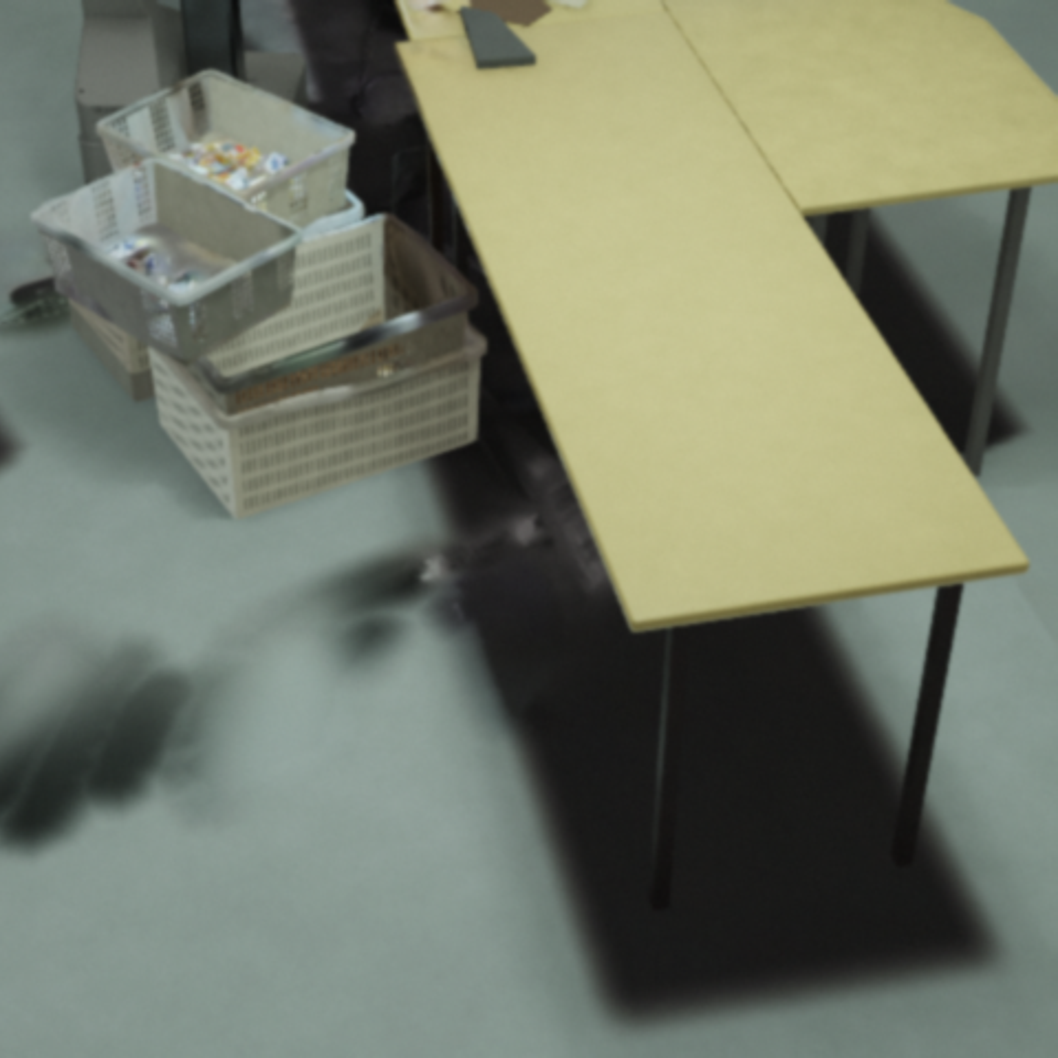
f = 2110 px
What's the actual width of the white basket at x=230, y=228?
about 52 centimetres

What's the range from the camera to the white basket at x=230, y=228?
about 437 centimetres

